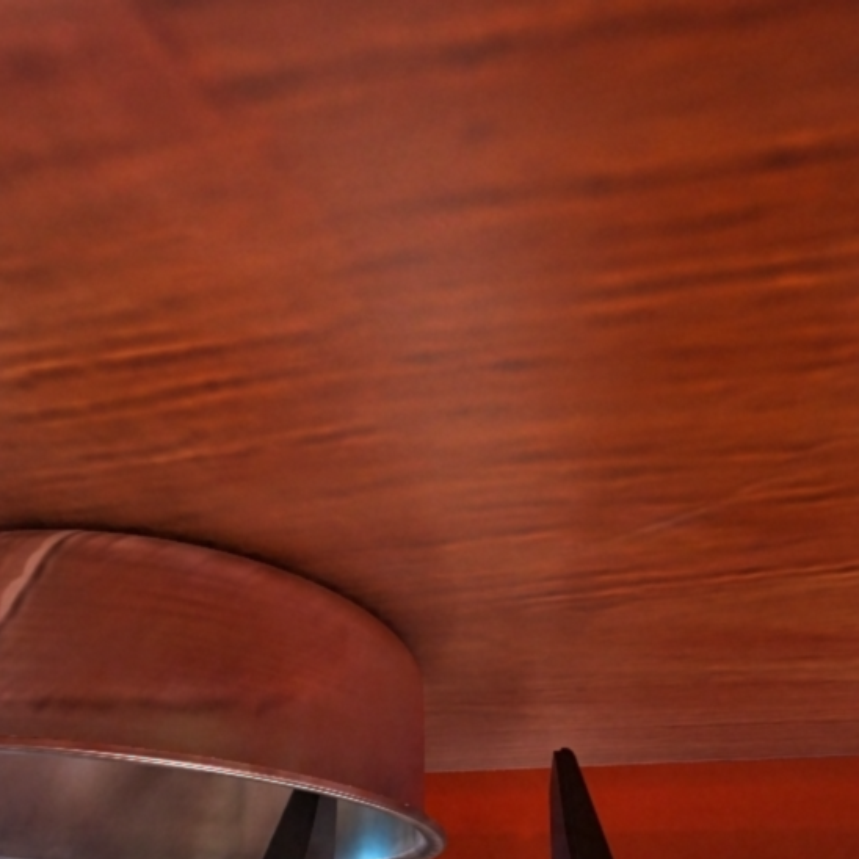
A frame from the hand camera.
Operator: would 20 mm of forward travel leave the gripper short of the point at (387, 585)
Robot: No
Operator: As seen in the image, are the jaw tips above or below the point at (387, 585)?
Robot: In the image, the jaw tips are below the point at (387, 585).
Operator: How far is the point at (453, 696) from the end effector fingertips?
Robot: I estimate 1.1 in.
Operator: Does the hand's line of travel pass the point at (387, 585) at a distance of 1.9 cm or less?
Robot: No
